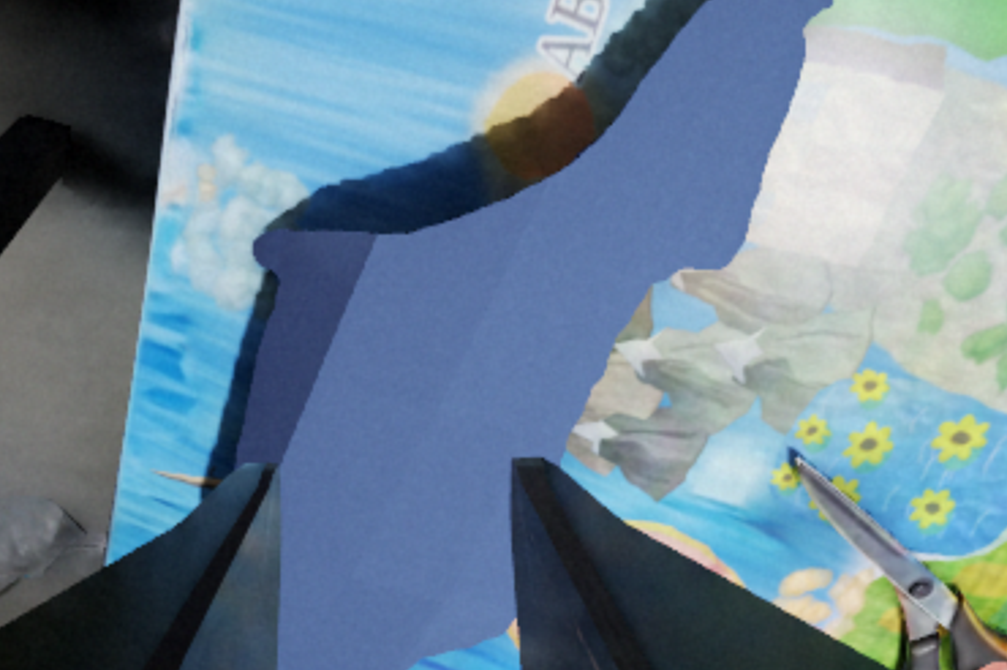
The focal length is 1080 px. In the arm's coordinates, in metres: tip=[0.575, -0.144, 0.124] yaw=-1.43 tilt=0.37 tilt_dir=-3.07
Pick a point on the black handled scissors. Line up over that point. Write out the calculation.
Black handled scissors: at (932, 600)
Spot straight below the gripper: (413, 85)
Offset right in the image ≈ 0.202 m
Offset up in the image ≈ -0.203 m
Image right, in the arm's axes = (cos(yaw), sin(yaw)) = (cos(-1.43), sin(-1.43)) = (0.140, -0.990)
Image up, in the arm's axes = (-sin(yaw), cos(yaw)) = (0.990, 0.140)
Move = offset right × image right + offset up × image up = 0.202 × (0.140, -0.990) + (-0.203) × (0.990, 0.140) = (-0.173, -0.228) m
New position = tip + move = (0.575, -0.144) + (-0.173, -0.228) = (0.402, -0.372) m
Length of the move = √((-0.173)² + (-0.228)²) = 0.286 m
Lined up already (within 0.02 m)? 0.286 ≥ 0.02, so no
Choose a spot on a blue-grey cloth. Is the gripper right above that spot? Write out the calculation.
Blue-grey cloth: at (507, 300)
Spot straight below the gripper: (413, 85)
Offset right in the image ≈ 0.031 m
Offset up in the image ≈ -0.062 m
Image right, in the arm's axes = (cos(yaw), sin(yaw)) = (cos(-1.43), sin(-1.43)) = (0.140, -0.990)
Image up, in the arm's axes = (-sin(yaw), cos(yaw)) = (0.990, 0.140)
Move = offset right × image right + offset up × image up = 0.031 × (0.140, -0.990) + (-0.062) × (0.990, 0.140) = (-0.057, -0.039) m
New position = tip + move = (0.575, -0.144) + (-0.057, -0.039) = (0.518, -0.183) m
Length of the move = √((-0.057)² + (-0.039)²) = 0.069 m
Lined up (within 0.02 m)? 0.069 ≥ 0.02, so no
